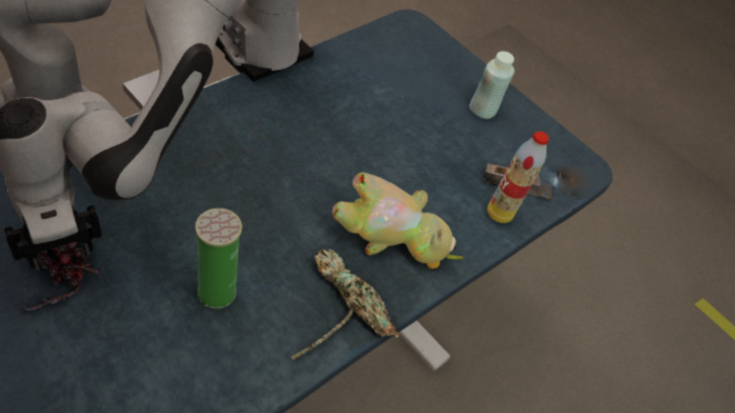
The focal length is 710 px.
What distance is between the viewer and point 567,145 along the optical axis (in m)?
1.626

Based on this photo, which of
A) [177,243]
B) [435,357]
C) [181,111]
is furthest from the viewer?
[435,357]

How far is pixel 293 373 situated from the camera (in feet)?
3.833

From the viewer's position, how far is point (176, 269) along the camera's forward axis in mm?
1248

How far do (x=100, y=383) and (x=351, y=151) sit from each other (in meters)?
0.671

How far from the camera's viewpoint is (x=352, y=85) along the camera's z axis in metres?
1.622

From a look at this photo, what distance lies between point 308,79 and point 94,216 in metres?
0.633

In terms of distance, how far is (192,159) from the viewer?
55.37 inches

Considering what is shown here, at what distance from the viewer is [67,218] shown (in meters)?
1.032

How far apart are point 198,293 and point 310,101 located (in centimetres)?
53.7

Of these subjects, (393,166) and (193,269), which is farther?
(393,166)

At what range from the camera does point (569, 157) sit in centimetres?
160.2

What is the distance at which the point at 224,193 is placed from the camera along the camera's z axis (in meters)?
1.368

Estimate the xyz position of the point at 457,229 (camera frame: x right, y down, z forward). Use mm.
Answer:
(179, 45, 1417)

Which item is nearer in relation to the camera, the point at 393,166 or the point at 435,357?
the point at 393,166

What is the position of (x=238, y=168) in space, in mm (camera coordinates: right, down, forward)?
(-255, -75, 1413)

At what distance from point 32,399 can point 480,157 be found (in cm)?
97.4
